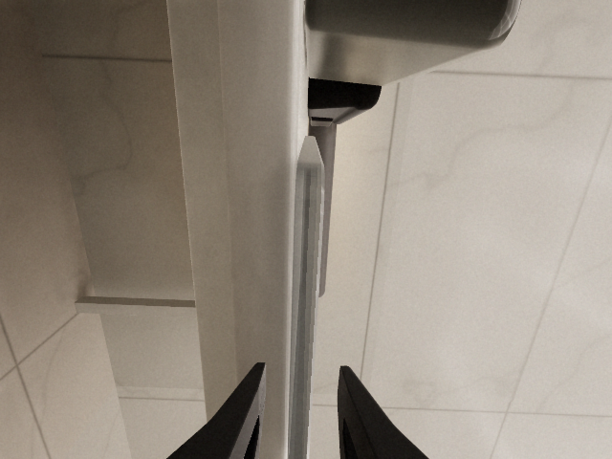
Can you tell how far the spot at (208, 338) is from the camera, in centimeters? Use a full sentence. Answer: The spot at (208, 338) sits 21.1 centimeters from the camera.
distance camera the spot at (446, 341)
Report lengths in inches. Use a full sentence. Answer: Along the camera's viewing axis, the spot at (446, 341) is 44.6 inches out.
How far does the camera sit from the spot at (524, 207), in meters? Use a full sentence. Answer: The spot at (524, 207) lies at roughly 0.958 meters from the camera.
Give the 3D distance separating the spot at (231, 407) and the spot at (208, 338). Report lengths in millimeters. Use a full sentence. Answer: The estimated distance from the spot at (208, 338) to the spot at (231, 407) is 150 millimeters.
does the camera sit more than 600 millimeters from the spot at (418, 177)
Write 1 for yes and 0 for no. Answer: 1
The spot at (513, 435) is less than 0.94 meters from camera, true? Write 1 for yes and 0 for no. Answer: 0
